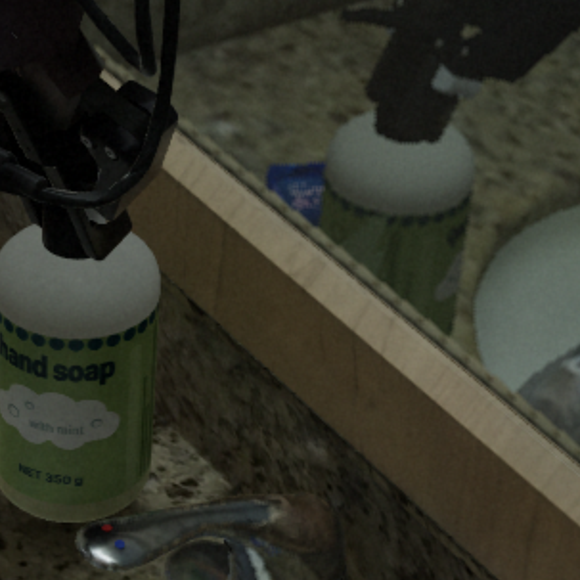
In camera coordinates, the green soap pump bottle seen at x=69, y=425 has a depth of 795 millimeters.
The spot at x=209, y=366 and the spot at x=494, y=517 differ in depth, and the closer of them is the spot at x=494, y=517.
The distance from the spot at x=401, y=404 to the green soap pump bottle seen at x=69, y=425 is 137 millimeters.
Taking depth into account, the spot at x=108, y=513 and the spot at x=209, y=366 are 86 millimeters apart.
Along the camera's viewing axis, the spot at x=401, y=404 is 759 millimeters out.
